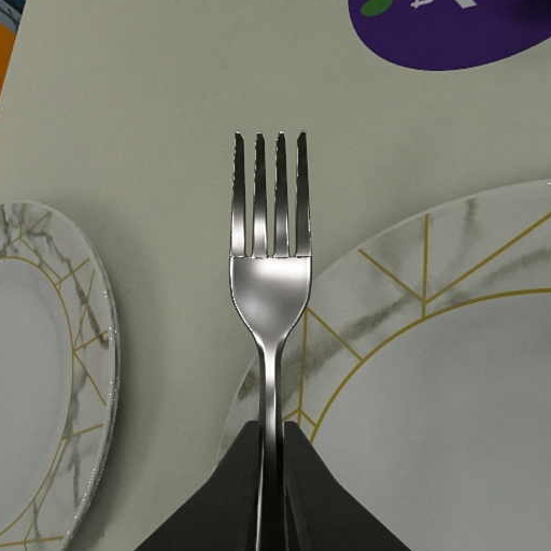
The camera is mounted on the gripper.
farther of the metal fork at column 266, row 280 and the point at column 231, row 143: the point at column 231, row 143
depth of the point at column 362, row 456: 16.7 cm
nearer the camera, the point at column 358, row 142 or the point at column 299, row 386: the point at column 299, row 386
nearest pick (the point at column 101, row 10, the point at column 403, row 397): the point at column 403, row 397
